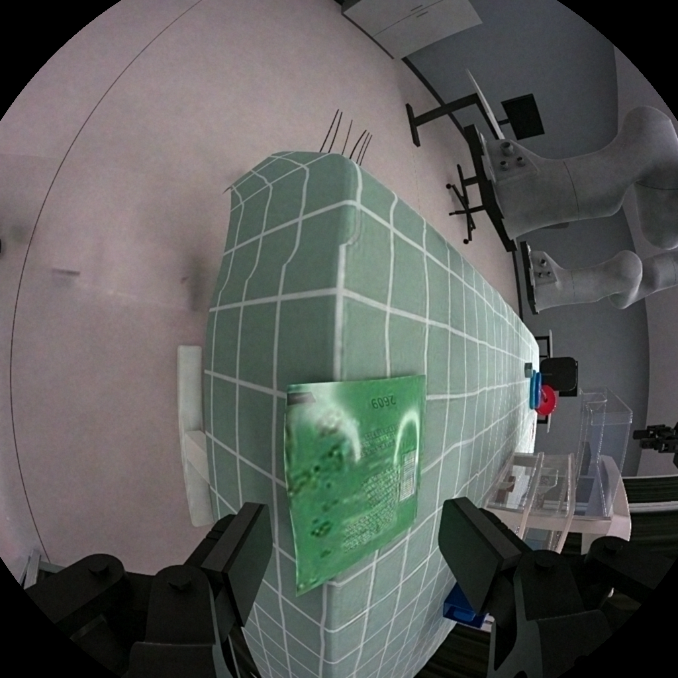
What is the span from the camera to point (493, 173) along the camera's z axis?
356 mm

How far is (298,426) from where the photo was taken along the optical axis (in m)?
0.09

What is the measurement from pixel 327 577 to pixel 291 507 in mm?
51

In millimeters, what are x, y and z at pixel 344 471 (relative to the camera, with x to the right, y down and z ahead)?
(2, 53, 102)

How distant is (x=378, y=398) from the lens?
121mm

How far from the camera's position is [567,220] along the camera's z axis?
1.079 feet

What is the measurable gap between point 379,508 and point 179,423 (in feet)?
2.39

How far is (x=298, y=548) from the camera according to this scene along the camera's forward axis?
8.7 centimetres

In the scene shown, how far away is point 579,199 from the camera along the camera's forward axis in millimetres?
278

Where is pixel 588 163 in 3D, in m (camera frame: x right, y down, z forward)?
(0.389, -0.274, 0.242)

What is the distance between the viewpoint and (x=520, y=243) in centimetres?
72.8

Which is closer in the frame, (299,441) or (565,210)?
(299,441)

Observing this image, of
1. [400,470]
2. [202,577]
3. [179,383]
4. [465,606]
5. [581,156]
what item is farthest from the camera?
[179,383]

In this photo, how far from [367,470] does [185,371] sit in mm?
714

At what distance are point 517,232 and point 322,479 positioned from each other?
19.33 inches

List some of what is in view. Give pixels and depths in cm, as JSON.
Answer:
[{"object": "green packet", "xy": [326, 450], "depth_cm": 9.9}]

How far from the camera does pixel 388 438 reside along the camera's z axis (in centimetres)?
12.1

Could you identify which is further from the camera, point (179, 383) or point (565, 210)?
point (179, 383)
